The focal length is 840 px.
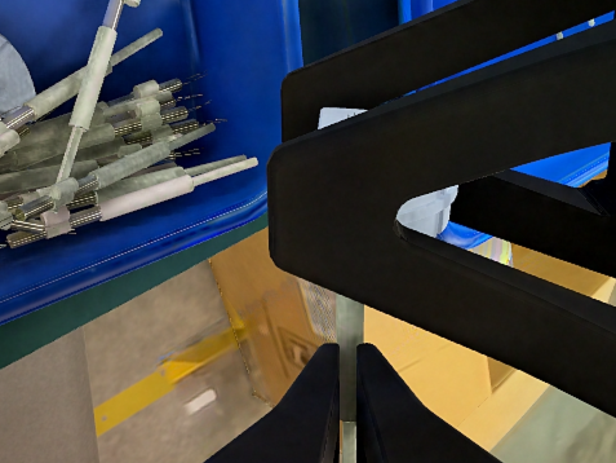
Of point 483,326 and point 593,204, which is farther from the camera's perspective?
point 593,204

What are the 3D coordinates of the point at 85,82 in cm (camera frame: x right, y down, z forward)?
(-5.4, -3.6, 20.6)

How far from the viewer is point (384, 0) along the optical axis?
11.30 inches

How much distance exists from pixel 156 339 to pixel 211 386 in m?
0.14

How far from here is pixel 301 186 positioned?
9.6cm

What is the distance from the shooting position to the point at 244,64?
234mm

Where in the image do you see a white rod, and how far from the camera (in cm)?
(67,190), 19.5 cm

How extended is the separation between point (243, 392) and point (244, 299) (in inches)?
8.19

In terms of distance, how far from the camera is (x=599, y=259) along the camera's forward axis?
149mm

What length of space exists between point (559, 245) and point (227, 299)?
3.467 ft

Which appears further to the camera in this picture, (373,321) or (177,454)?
(177,454)

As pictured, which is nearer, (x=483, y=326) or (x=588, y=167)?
(x=483, y=326)

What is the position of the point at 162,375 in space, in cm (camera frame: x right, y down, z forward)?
(-20.2, 19.9, 117.2)

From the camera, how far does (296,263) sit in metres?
0.10

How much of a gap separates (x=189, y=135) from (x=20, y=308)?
67 millimetres

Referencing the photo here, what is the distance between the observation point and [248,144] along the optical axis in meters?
0.24

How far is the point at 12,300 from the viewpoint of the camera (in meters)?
0.20

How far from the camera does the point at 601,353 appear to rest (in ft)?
0.31
